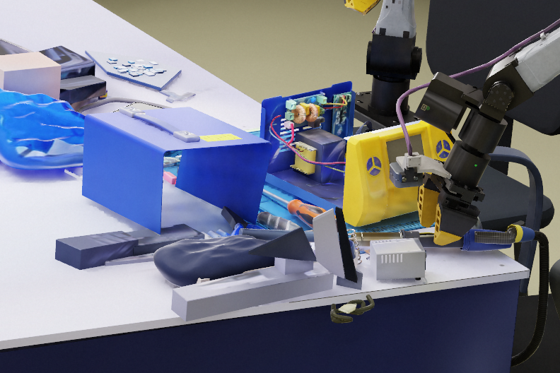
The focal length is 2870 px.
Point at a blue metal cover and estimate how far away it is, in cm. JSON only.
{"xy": [136, 195], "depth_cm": 411.8}
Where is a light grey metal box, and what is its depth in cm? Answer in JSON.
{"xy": [400, 251], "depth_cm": 404.6}
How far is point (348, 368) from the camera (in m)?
4.05
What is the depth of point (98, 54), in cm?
492.4
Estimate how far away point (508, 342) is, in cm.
419.8
